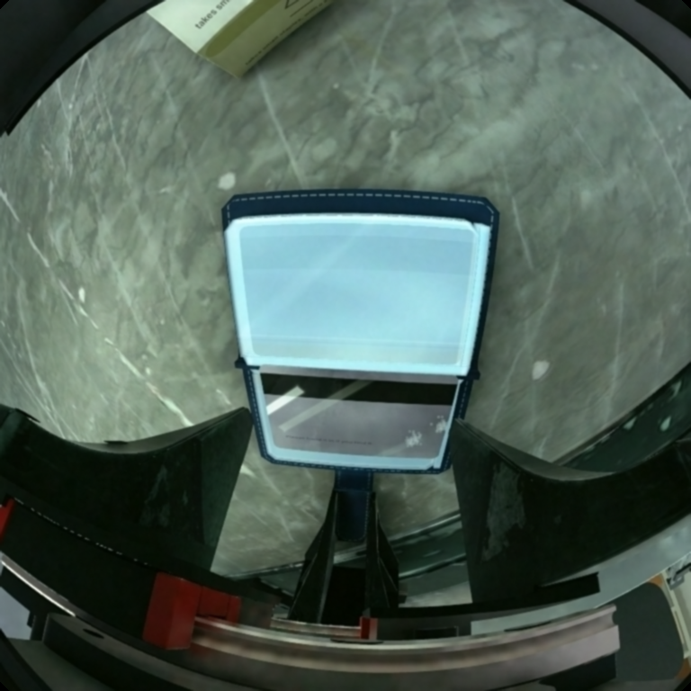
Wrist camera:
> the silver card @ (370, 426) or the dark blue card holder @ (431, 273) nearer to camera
The dark blue card holder.
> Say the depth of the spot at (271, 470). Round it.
0.19 m.
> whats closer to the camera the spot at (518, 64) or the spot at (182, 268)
The spot at (518, 64).
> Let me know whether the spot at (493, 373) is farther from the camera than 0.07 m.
Yes.
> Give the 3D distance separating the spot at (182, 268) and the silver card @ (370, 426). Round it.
0.11 m.
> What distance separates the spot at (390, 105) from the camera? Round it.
0.10 m.
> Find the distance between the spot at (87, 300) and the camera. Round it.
0.15 m.
